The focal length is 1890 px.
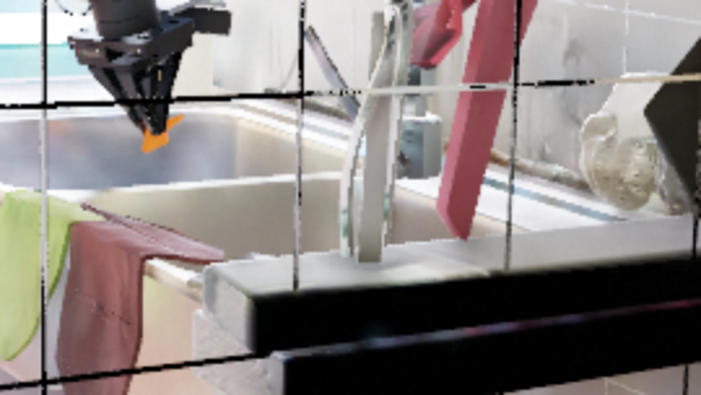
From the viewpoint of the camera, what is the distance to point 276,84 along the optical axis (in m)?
2.055

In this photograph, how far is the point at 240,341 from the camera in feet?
3.573

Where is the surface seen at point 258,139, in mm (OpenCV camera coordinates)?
(-92, -59, 1905)

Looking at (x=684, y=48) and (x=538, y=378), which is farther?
(x=684, y=48)

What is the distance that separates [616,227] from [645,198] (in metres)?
0.190

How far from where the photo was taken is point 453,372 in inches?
44.80

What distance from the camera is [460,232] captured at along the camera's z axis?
3.983 feet

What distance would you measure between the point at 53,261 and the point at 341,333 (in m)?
0.338

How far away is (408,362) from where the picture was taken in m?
1.120

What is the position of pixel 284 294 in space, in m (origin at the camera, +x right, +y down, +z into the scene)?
(-0.038, 0.056, 1.085)

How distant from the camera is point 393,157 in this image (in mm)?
1139

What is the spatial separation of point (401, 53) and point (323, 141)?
27.00 inches

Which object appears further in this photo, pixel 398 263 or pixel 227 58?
pixel 227 58

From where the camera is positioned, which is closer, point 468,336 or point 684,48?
point 468,336

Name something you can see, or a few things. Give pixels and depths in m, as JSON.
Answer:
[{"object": "maroon cloth", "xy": [112, 274], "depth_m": 1.287}]

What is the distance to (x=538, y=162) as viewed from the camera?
1.634m

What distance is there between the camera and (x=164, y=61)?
1684mm

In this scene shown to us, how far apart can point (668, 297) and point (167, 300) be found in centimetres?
34.2
